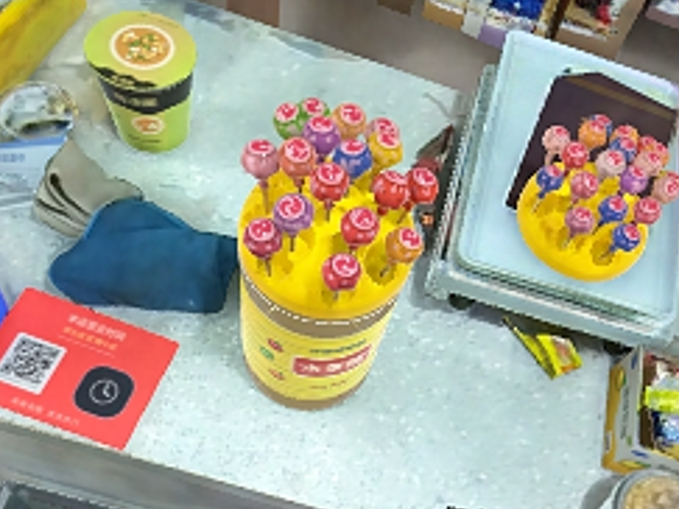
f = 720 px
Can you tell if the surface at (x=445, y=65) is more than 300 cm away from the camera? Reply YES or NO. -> NO
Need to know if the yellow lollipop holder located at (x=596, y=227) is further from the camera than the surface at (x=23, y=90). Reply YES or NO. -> NO
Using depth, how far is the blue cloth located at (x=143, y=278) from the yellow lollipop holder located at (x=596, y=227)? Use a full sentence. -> The yellow lollipop holder located at (x=596, y=227) lies at a distance from the blue cloth located at (x=143, y=278) of about 45.2 cm.
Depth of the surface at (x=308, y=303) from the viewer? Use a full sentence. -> The distance between the lens and the surface at (x=308, y=303) is 52.4 cm.
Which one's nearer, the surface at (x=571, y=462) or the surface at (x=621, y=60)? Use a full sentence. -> Depth-wise, of the surface at (x=571, y=462) and the surface at (x=621, y=60), the nearer is the surface at (x=571, y=462).
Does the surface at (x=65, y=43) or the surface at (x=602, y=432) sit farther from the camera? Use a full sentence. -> Comparing the surface at (x=602, y=432) and the surface at (x=65, y=43), the more distant object is the surface at (x=65, y=43).
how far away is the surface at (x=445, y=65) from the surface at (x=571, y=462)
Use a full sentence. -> Measured point to point, the surface at (x=571, y=462) and the surface at (x=445, y=65) are 148.8 cm apart.
